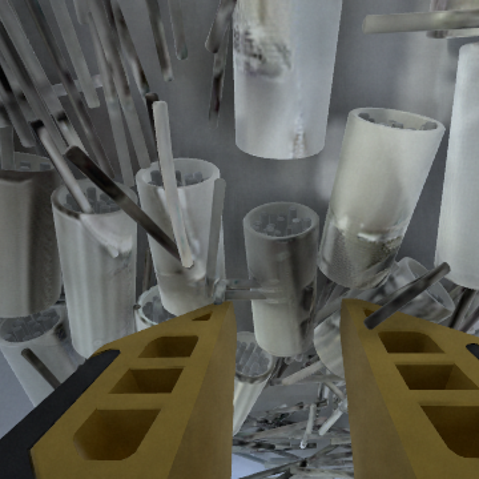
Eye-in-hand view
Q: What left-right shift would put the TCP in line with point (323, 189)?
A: right 1.0cm
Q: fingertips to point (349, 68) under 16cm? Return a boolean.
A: true
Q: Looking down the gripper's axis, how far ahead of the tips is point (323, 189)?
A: 1.7cm
